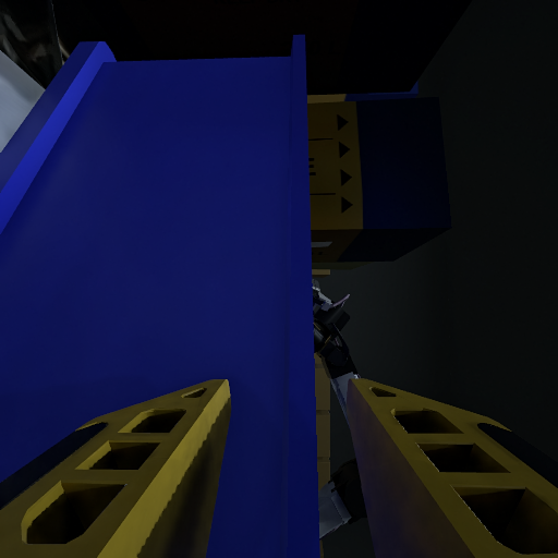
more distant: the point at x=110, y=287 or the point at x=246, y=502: the point at x=110, y=287
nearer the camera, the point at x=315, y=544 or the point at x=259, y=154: the point at x=315, y=544
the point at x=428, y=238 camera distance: 1.332m
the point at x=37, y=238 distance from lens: 0.165m
